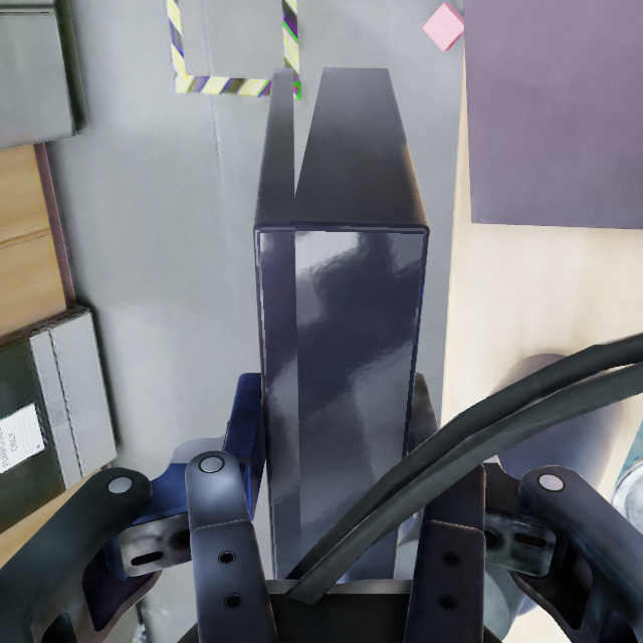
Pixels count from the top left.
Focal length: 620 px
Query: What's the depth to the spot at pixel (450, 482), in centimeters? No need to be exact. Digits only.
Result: 10
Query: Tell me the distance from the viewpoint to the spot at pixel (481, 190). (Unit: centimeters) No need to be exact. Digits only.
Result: 43
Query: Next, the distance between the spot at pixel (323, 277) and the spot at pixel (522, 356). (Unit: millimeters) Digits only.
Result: 381
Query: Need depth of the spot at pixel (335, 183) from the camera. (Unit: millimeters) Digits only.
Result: 149
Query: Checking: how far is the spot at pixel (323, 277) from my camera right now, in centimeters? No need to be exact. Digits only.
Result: 13
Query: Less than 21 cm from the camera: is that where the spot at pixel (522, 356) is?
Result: nope
